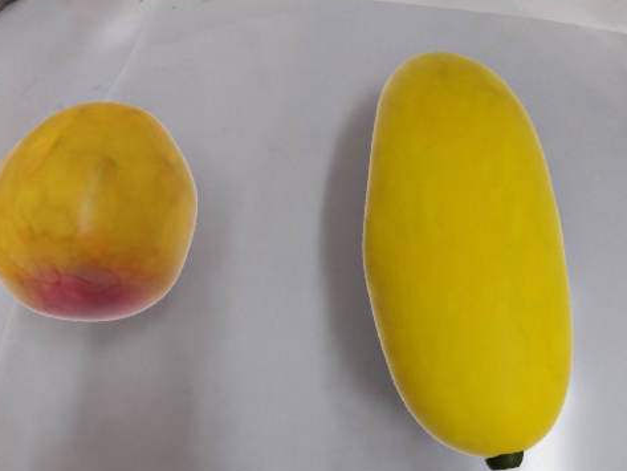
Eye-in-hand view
Which is the more faraway one, the spot at pixel [487, 384] or the spot at pixel [146, 133]?
My answer is the spot at pixel [146, 133].
Depth estimate for the spot at pixel [169, 204], please. [mm]
That's 101 mm.
Estimate the camera's range to the yellow elongated produce at [484, 262]. [mm]
Close to 80 mm.
What is the Euclidean distance between the yellow elongated produce at [484, 262] and the spot at pixel [64, 281] in mm?
Roughly 94 mm in a straight line.
